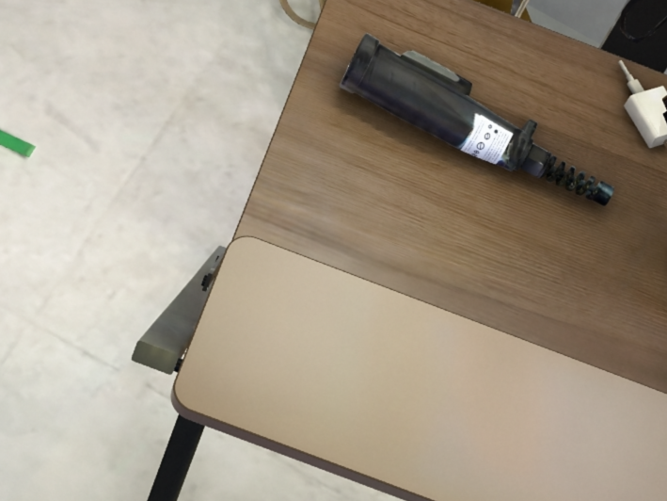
farther target (the black cylindrical handle at pixel (444, 95), the surface at (96, 11)) ... The surface at (96, 11).
depth reading for the surface at (67, 444) ... 2.0 meters.
distant one of the surface at (420, 451), the white power adapter at pixel (646, 104) ... The white power adapter at pixel (646, 104).
